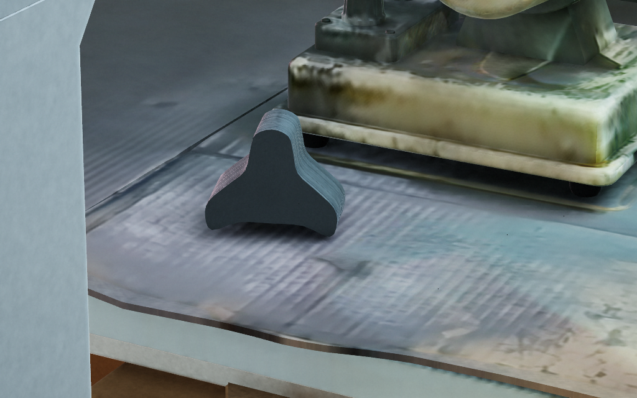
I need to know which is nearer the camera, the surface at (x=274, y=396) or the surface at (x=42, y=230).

the surface at (x=42, y=230)

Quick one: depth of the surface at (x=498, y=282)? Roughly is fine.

5 ft

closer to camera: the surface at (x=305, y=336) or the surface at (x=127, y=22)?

the surface at (x=305, y=336)

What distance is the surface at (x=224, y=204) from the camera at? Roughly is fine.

5 ft

